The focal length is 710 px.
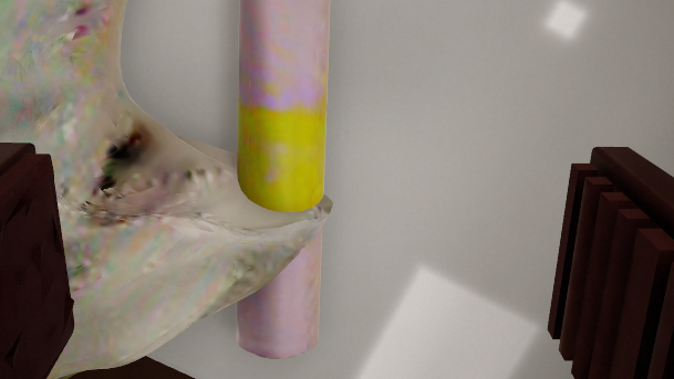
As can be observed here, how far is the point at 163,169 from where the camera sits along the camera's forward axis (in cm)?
23.2

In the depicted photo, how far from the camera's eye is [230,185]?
249mm

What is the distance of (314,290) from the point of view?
256 mm

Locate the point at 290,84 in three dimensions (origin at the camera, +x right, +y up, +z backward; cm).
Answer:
(-1.5, 3.5, -23.4)

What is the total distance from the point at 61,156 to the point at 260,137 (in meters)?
0.064

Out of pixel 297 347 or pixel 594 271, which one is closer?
pixel 594 271

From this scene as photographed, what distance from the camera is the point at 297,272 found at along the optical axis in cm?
24.9

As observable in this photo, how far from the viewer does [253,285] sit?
0.238 meters

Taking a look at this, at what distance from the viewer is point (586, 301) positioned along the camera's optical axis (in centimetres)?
6.8

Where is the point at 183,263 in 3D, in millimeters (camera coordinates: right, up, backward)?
(-50, -24, -231)

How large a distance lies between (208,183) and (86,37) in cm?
6.2

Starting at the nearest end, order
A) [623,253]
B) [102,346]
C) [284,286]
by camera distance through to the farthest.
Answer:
[623,253] < [102,346] < [284,286]

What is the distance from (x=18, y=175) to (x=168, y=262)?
0.542 feet

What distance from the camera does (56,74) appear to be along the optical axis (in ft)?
0.726

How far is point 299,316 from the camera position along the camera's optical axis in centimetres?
25.3

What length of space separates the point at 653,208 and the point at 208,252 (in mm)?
189

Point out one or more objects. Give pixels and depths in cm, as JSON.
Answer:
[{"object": "pink roll", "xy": [275, 73], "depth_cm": 23.3}]

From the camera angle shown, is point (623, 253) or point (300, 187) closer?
point (623, 253)
